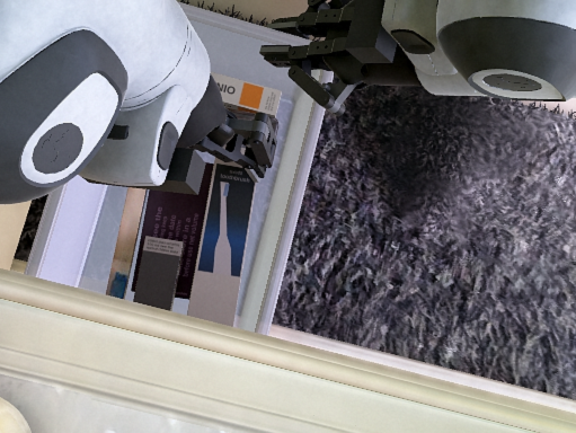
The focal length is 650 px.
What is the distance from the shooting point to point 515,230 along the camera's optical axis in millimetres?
790

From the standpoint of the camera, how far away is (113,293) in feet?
2.091

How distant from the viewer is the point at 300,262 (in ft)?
2.491

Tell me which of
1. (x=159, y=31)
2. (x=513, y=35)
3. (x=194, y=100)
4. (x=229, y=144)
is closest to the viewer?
(x=513, y=35)

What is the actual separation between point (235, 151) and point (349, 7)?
0.153m

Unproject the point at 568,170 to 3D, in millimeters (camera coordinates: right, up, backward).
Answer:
(351, 57, -807)

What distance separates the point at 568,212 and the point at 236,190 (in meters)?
0.434

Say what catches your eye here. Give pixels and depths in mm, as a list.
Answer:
- long thin wooden block (126,239): 645 mm
- small grey box (159,265): 620 mm

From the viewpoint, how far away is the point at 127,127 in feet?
1.410

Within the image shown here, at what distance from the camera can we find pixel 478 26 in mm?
336

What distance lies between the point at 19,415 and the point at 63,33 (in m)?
0.191

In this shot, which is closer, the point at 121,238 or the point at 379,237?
the point at 121,238

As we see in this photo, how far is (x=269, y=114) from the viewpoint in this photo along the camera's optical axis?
0.671m

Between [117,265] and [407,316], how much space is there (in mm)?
340

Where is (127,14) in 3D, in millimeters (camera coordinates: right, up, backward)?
(-90, 113, -362)

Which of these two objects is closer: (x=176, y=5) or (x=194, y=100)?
(x=176, y=5)

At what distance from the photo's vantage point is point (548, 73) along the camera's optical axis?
34.3cm

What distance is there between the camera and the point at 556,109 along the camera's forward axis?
82.2cm
